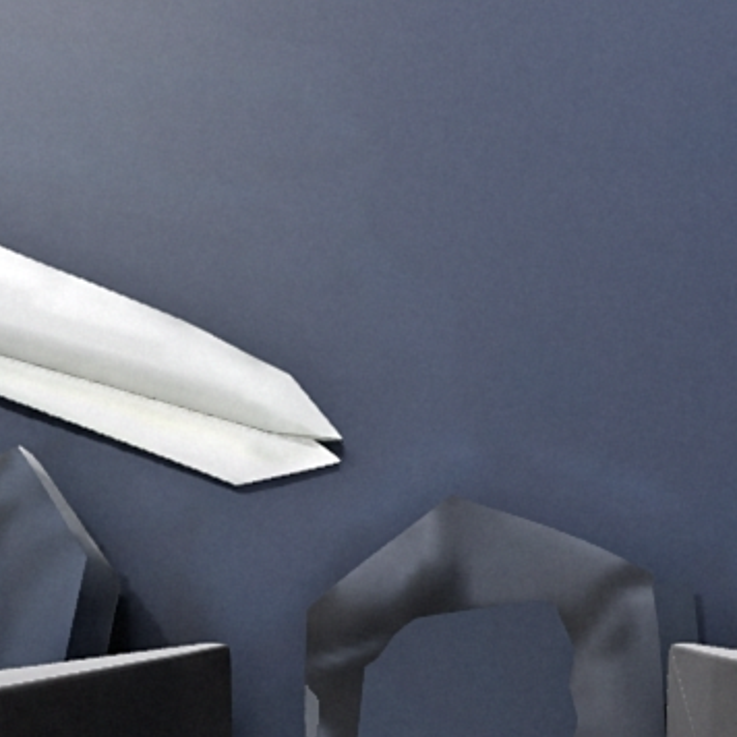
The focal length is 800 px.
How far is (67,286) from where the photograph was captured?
12.8cm

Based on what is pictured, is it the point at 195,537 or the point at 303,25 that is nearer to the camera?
the point at 195,537

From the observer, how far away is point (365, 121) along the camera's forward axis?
140 millimetres

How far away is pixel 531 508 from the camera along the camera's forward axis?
0.360ft

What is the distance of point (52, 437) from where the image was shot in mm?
123

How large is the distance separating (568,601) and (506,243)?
0.056 meters

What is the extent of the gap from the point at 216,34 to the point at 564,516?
0.109m

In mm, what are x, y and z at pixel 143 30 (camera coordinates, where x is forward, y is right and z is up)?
(155, -42, 64)

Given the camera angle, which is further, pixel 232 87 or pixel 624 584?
pixel 232 87

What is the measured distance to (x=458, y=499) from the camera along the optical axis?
109 millimetres

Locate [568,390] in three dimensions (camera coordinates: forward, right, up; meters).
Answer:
(0.116, 0.030, -0.003)

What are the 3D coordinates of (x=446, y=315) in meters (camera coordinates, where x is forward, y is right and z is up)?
(0.123, 0.012, 0.008)

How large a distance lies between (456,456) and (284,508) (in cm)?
2.5

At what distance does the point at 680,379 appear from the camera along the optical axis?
114 millimetres

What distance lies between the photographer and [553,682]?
0.324 ft

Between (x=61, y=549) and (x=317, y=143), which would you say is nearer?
(x=61, y=549)

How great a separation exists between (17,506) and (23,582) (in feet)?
0.034

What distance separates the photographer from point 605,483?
0.360ft

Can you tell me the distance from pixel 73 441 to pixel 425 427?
0.166 ft

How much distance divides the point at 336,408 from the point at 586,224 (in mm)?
50

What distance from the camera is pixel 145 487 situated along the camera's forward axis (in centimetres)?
11.8
